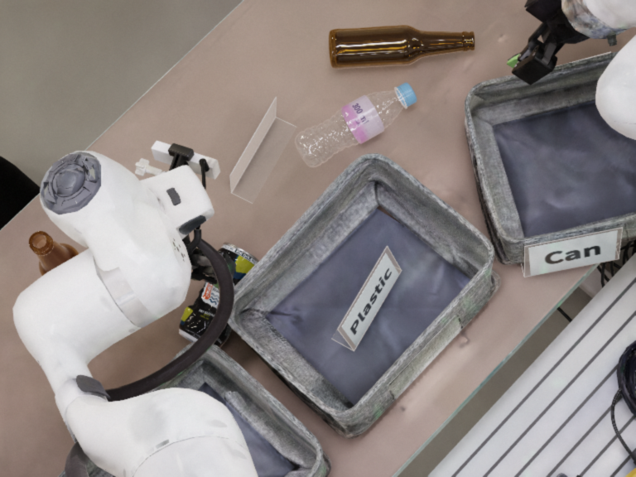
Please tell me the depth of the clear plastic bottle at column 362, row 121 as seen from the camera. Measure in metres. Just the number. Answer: 1.80
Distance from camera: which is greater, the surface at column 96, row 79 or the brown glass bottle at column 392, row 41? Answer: surface at column 96, row 79
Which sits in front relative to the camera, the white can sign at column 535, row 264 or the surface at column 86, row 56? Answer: white can sign at column 535, row 264
